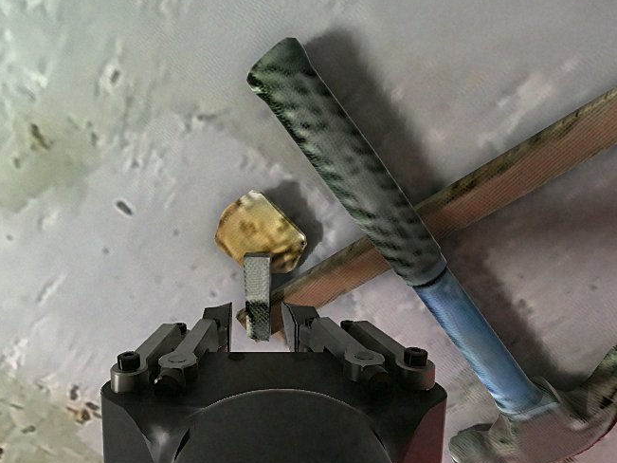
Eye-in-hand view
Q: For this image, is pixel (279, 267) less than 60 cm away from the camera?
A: Yes
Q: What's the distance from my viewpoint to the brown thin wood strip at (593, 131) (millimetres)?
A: Roughly 233 mm
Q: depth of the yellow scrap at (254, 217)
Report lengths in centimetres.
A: Roughly 24.8 cm
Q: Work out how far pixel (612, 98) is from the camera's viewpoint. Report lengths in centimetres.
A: Roughly 22.8 cm
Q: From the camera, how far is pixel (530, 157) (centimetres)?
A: Roughly 23.8 cm
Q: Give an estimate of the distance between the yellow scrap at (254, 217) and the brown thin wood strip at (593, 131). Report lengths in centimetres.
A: Roughly 16.7 cm
